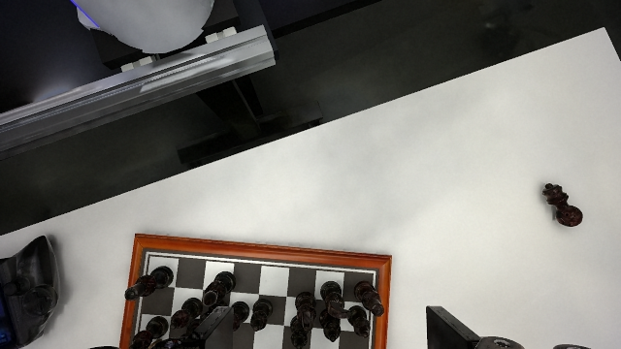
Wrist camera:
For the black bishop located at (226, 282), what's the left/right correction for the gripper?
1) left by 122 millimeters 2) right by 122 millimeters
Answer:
1)
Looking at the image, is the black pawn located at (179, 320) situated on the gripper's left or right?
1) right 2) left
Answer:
2)
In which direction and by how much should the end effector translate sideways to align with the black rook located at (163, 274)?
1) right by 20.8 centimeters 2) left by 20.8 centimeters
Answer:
2)
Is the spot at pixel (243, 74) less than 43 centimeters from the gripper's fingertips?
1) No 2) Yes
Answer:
2)
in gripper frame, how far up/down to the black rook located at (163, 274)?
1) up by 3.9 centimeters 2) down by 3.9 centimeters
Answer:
2)
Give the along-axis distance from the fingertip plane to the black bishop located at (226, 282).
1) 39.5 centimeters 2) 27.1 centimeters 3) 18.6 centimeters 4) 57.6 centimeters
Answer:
2)
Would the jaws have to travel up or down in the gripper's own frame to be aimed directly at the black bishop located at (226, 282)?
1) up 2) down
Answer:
2)
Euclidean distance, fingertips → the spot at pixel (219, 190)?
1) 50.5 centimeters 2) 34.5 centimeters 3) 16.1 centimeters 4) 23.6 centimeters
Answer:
2)
